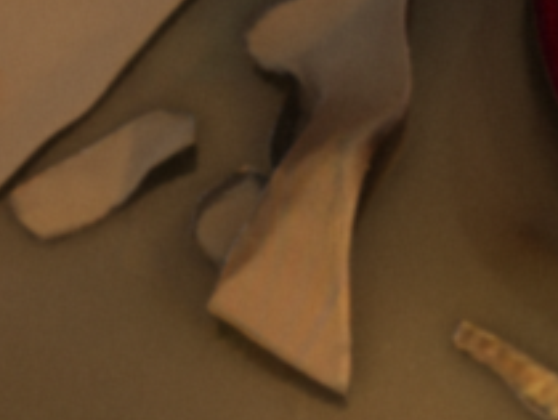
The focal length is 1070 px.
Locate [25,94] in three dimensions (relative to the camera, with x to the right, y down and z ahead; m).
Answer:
(-0.103, -0.047, 0.441)

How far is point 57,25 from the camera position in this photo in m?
0.449

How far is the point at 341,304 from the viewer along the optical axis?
392 millimetres

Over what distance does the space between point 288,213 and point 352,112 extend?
0.043 m

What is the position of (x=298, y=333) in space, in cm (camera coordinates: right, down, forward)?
(0.7, 4.5, 38.8)

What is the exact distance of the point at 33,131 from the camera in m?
0.433

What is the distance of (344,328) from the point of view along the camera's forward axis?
1.286ft

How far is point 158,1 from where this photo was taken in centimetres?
44.5

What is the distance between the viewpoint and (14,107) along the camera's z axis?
440 millimetres

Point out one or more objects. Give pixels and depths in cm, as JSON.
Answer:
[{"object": "crumpled cream fabric offcut", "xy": [330, 174], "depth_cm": 38.4}]

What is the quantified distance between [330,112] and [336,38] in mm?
44

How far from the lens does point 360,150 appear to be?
385mm

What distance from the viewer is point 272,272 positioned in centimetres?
38.6
